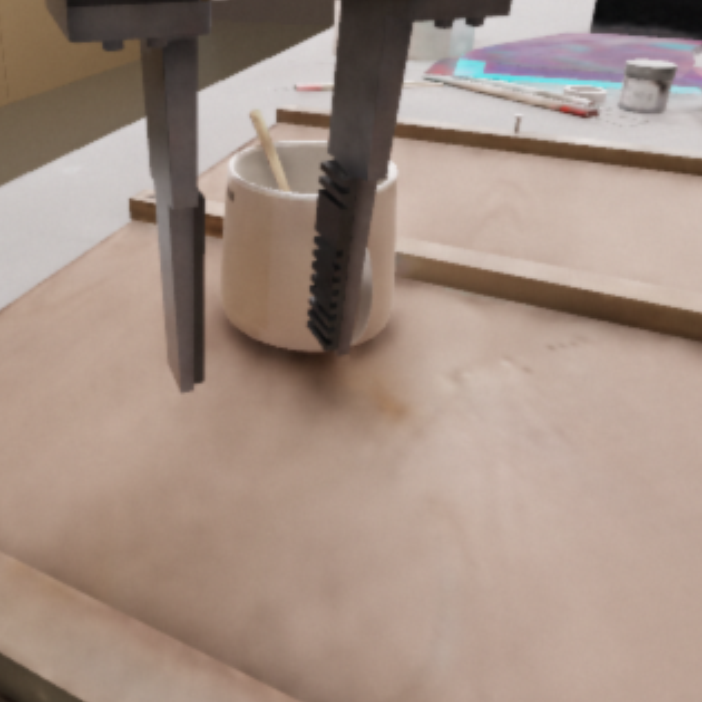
Next: point (629,371) or the purple sheets at (513,59), which is closer to the camera?
Of point (629,371) and the purple sheets at (513,59), the camera is closer to point (629,371).
What's the length of the vector from point (529,671) to point (339,698)?
The Euclidean distance from point (529,671) to point (339,698) measures 2.1 in.
Point (504,602) or point (560,498), which one's closer?
Of the two, point (560,498) and point (504,602), the one nearest the camera is point (504,602).
